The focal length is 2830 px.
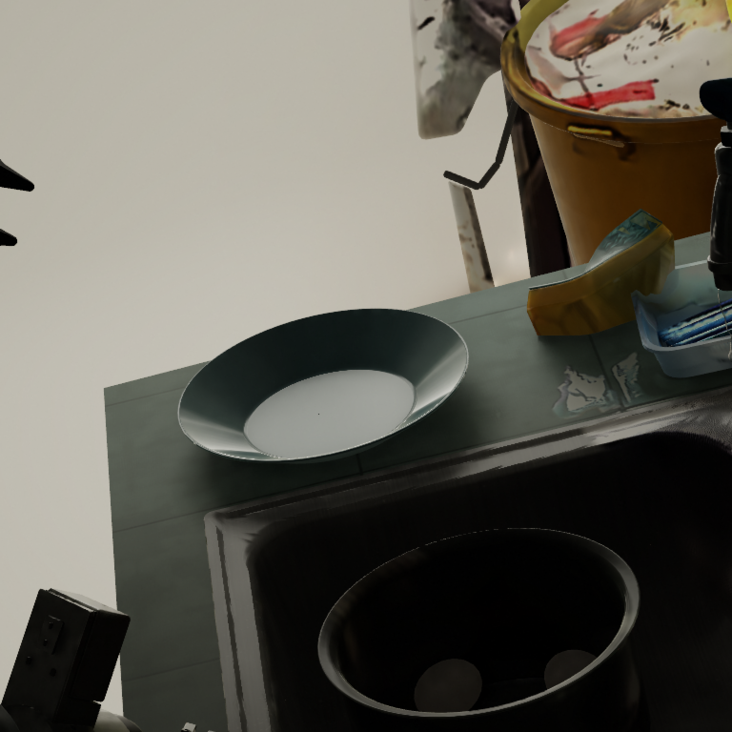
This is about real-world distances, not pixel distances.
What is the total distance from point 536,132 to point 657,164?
184mm

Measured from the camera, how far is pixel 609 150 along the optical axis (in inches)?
103.96

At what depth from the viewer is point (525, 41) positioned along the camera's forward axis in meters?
2.825

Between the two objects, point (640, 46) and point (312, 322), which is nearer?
point (312, 322)

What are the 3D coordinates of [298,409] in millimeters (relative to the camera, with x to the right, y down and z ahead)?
(-53, 34, 2248)

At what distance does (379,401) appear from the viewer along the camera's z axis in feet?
7.319

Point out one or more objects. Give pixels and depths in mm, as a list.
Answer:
- egg (452,674): 2062 mm

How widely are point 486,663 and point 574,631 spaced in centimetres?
7.7

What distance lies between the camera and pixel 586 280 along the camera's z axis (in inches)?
87.13

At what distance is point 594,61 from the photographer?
107.86 inches

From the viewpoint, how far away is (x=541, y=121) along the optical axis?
2.716 m

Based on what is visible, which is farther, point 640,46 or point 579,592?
point 640,46

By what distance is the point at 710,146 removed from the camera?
2.590 m

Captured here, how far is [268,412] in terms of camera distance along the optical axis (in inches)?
88.74

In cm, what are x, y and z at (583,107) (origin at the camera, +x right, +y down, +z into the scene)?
(20.7, -24.6, 269.0)

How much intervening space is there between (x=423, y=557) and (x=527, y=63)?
869 millimetres

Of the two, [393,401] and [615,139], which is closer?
[393,401]

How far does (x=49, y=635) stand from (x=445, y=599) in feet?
2.694
